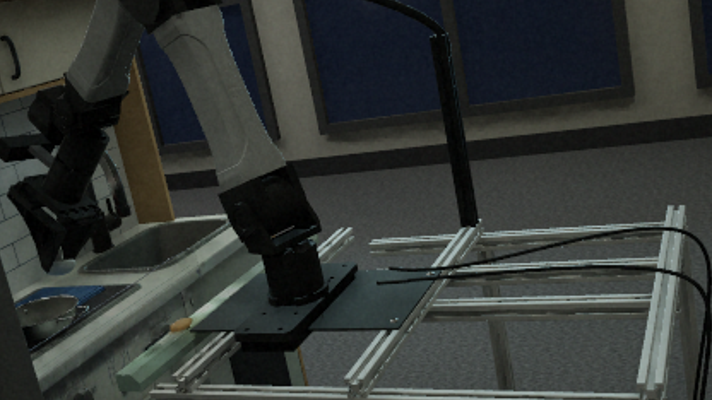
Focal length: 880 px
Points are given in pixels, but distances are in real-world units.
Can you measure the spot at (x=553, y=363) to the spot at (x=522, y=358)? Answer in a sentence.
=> A straight line from the spot at (x=553, y=363) to the spot at (x=522, y=358) would be 0.08 m long.
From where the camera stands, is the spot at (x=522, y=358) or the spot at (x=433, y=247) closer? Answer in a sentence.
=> The nearer to the camera, of the spot at (x=522, y=358) and the spot at (x=433, y=247), is the spot at (x=433, y=247).
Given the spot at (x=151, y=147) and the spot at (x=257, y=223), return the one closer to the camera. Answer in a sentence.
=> From the camera's viewpoint, the closer of the spot at (x=151, y=147) and the spot at (x=257, y=223) is the spot at (x=257, y=223).
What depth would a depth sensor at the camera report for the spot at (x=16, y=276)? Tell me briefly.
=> The depth of the spot at (x=16, y=276) is 1.30 m.
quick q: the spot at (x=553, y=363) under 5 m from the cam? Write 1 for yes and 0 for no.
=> 1
